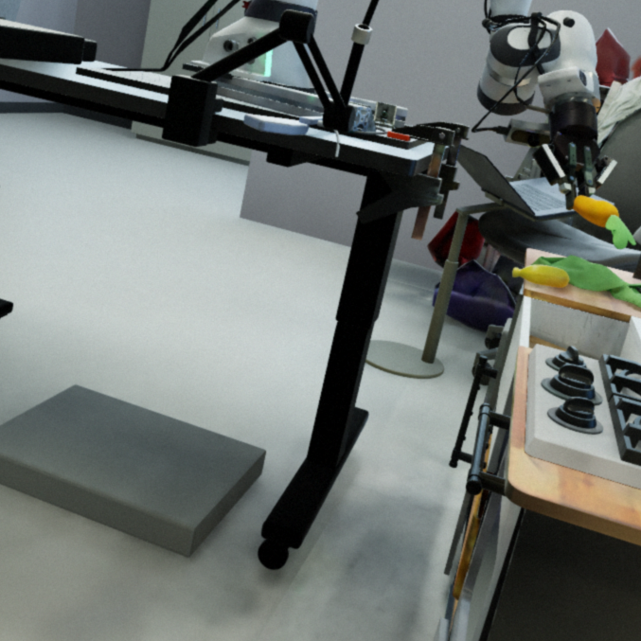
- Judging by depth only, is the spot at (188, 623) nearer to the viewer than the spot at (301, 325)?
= Yes.
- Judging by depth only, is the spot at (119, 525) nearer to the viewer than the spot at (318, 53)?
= No.
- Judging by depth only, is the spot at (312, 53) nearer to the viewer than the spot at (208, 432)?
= Yes.
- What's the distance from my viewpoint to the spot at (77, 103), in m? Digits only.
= 1.61
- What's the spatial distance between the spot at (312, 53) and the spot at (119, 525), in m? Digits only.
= 0.86
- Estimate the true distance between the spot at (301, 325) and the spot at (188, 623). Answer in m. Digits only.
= 1.54
